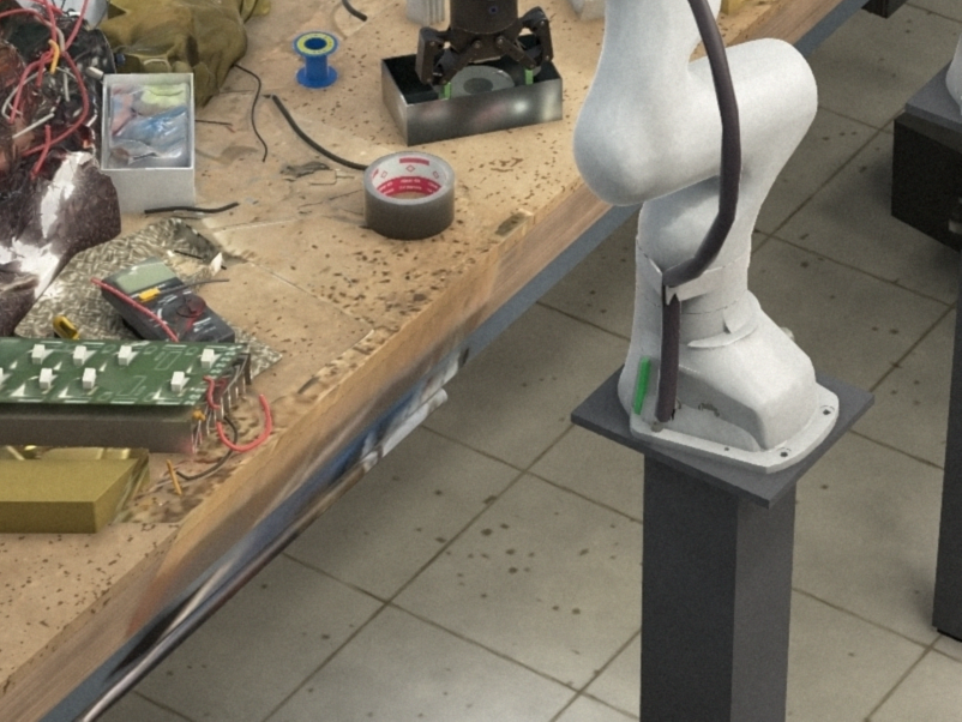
**Question:** To grasp the tape roll at (420, 226), what opening width is needed? (in m) Roughly is fine.
**Answer:** 0.1 m

